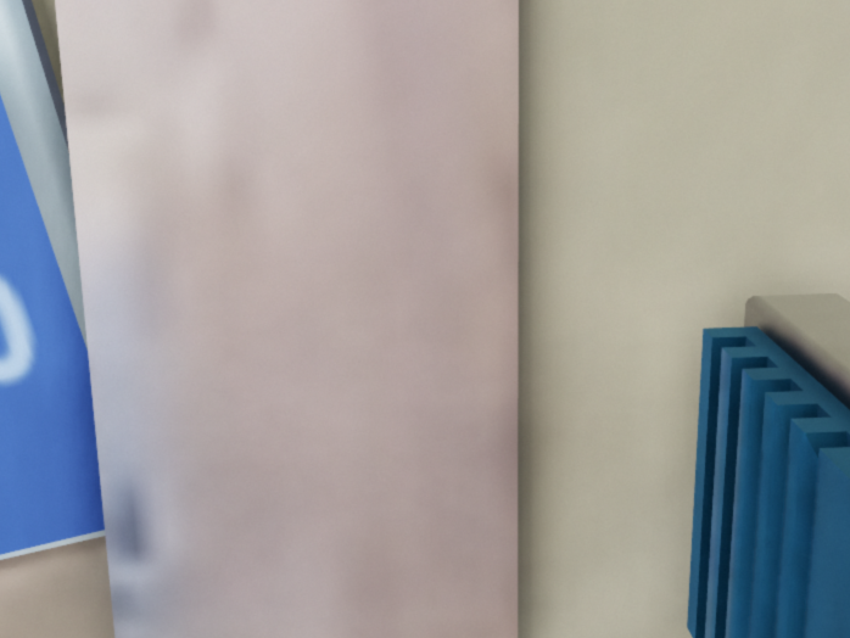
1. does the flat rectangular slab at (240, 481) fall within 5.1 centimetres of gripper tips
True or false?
True.
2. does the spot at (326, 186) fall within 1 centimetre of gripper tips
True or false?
False.
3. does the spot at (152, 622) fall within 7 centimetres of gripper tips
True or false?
True.
